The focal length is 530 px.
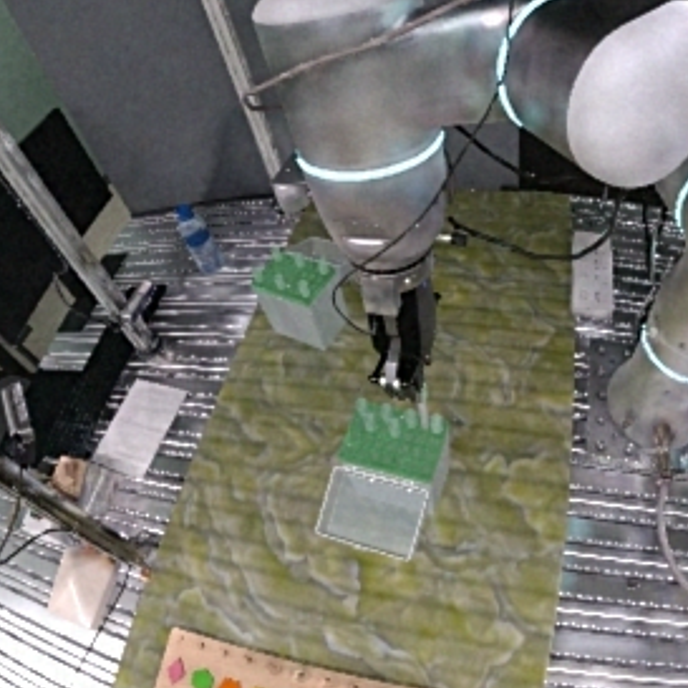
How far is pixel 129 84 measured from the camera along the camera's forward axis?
104.3cm

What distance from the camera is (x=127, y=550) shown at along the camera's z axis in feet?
2.333

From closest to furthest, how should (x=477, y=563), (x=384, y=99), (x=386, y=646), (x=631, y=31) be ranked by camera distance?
1. (x=631, y=31)
2. (x=384, y=99)
3. (x=386, y=646)
4. (x=477, y=563)

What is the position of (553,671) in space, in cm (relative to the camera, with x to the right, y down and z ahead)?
(27.5, 40.6, 54.2)

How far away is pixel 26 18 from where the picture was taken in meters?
0.892

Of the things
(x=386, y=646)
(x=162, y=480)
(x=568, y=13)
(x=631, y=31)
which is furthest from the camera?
(x=162, y=480)

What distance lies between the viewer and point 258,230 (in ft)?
3.951

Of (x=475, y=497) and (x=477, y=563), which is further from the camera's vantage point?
(x=475, y=497)

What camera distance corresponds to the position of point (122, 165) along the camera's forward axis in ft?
4.069

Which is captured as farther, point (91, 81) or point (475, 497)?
point (91, 81)

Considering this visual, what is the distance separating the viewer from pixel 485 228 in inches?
41.65

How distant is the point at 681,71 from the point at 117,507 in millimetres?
930

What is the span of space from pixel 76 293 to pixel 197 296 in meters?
0.349

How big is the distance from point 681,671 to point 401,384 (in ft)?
1.807

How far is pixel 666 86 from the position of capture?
0.200m

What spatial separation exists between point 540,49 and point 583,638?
652 millimetres

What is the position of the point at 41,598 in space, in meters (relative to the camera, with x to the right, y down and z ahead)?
(-0.537, 0.421, 0.738)

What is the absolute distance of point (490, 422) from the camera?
2.565 feet

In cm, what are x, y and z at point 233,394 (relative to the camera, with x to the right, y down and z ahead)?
(-19.6, 8.7, 91.7)

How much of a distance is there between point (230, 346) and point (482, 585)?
62.5cm

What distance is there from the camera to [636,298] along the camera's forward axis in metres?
0.878

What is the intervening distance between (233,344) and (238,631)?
1.770 ft

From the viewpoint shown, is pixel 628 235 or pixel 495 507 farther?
pixel 628 235
